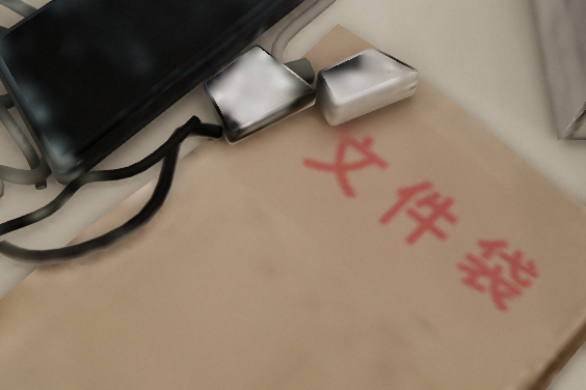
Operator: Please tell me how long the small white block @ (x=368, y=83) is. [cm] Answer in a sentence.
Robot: The real-world length of the small white block @ (x=368, y=83) comes to approximately 6.5 cm.
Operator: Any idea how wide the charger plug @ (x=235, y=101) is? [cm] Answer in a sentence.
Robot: The physical width of the charger plug @ (x=235, y=101) comes out to 5.9 cm.
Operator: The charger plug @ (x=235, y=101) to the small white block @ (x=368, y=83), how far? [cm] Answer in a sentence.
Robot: The small white block @ (x=368, y=83) lies at a distance from the charger plug @ (x=235, y=101) of about 8.6 cm.
